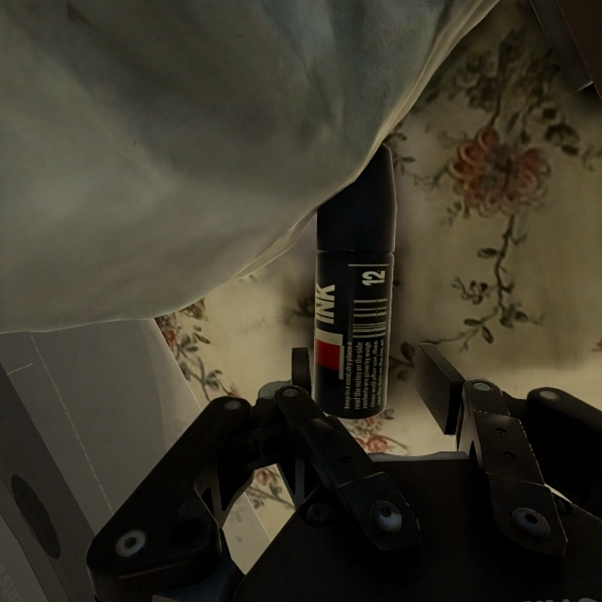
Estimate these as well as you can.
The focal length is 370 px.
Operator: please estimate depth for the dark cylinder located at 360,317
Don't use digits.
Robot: Fifteen centimetres.
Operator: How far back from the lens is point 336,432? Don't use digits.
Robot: Nine centimetres.
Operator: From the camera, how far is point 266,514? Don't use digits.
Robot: Twenty-three centimetres.
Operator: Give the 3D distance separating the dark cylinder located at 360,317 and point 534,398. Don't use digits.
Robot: Seven centimetres.
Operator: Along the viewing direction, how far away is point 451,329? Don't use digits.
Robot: Seventeen centimetres.
